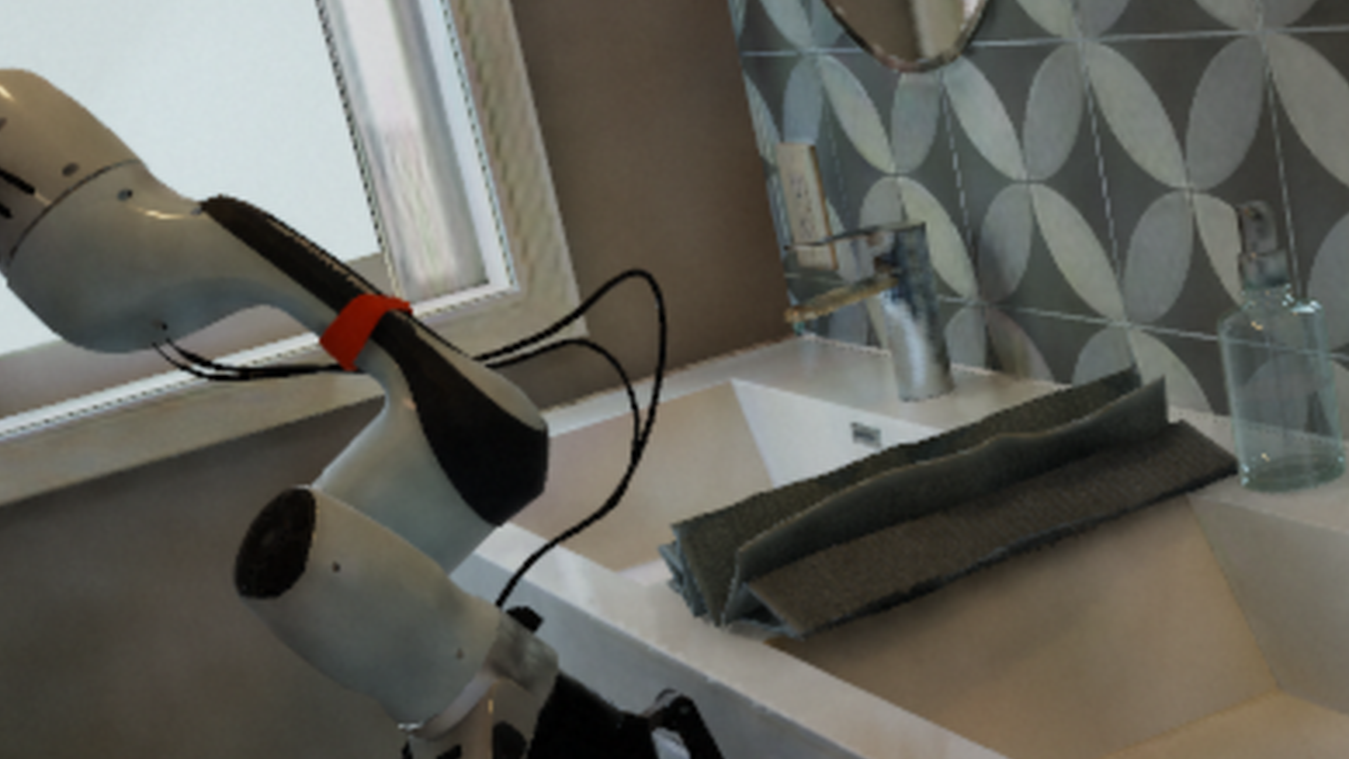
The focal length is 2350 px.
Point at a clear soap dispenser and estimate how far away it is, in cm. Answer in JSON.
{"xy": [1291, 362], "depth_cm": 153.3}
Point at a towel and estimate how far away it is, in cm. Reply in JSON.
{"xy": [958, 490], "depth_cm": 157.8}
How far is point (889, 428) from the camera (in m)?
2.002
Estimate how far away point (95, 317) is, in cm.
137.2
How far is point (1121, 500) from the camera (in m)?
1.590
